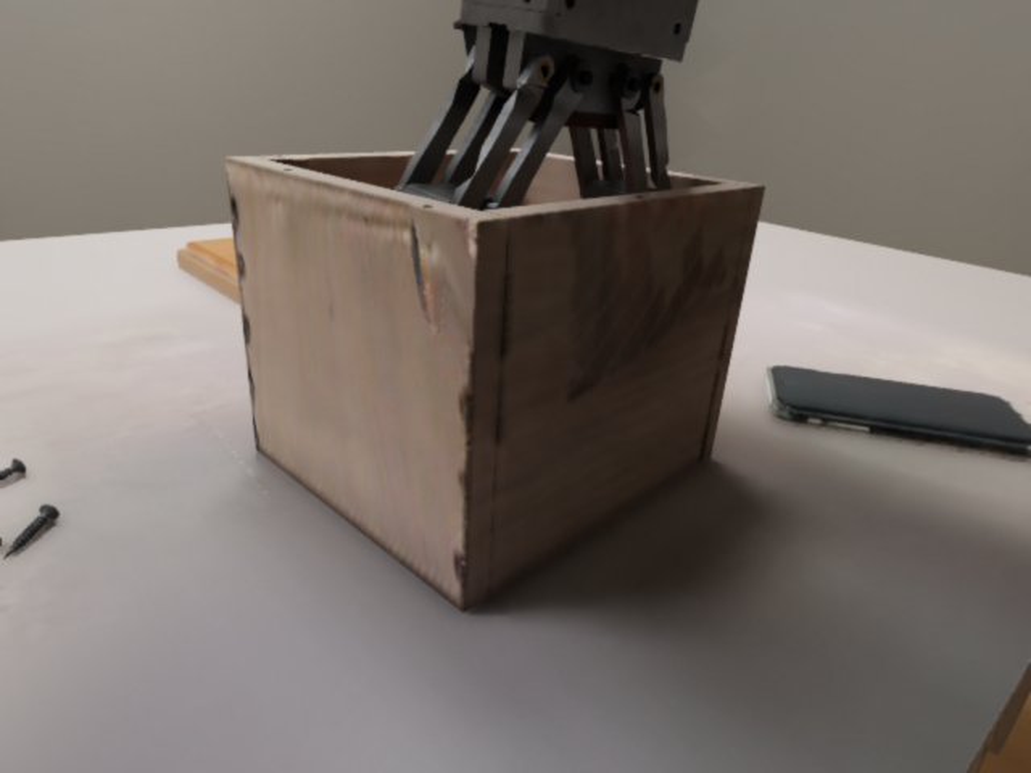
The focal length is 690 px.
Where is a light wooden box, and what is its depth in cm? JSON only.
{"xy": [534, 319], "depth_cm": 21.1}
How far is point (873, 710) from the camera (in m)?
0.208
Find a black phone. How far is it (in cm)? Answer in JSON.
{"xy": [996, 424], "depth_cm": 37.6}
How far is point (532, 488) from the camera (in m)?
0.240
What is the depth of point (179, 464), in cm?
31.1
